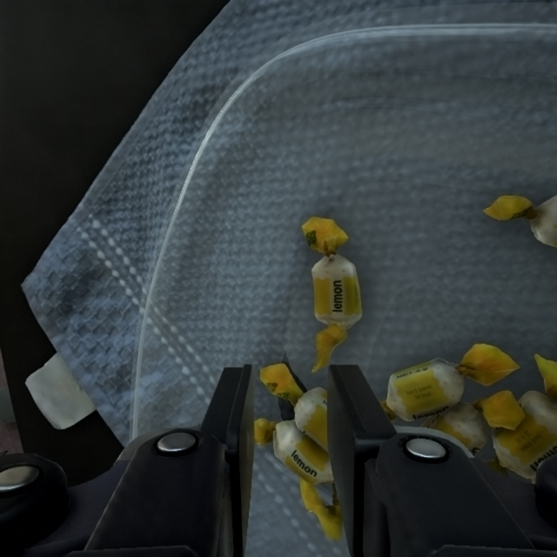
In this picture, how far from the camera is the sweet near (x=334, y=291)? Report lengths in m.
0.135 m

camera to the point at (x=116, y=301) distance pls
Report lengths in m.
0.188 m

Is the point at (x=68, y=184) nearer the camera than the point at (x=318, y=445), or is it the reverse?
the point at (x=318, y=445)

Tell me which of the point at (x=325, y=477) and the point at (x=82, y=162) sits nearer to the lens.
the point at (x=325, y=477)

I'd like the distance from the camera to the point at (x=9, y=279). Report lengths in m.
0.219 m

